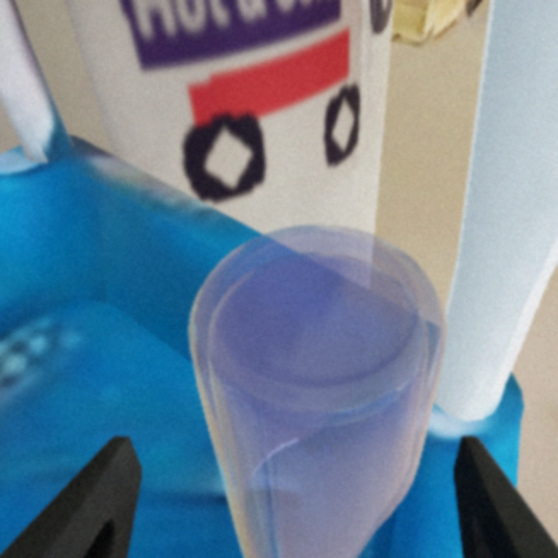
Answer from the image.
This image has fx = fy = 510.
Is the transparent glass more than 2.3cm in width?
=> Yes.
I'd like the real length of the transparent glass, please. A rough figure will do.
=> Around 9cm.
